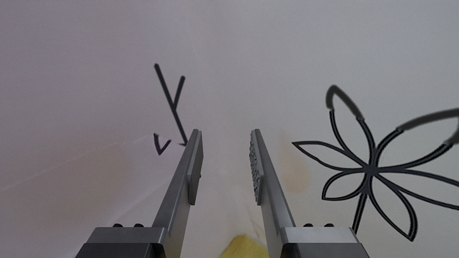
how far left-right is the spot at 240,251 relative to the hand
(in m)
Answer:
0.026 m to the right
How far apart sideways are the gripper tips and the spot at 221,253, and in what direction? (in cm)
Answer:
1.5 cm to the left
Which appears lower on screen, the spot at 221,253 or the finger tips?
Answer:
the spot at 221,253
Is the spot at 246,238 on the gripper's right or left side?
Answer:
right
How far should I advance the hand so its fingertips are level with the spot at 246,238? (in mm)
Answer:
144 mm
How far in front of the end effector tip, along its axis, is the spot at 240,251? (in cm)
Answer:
12.0 cm
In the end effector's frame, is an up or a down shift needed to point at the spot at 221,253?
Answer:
down
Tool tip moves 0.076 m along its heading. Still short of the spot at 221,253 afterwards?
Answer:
yes
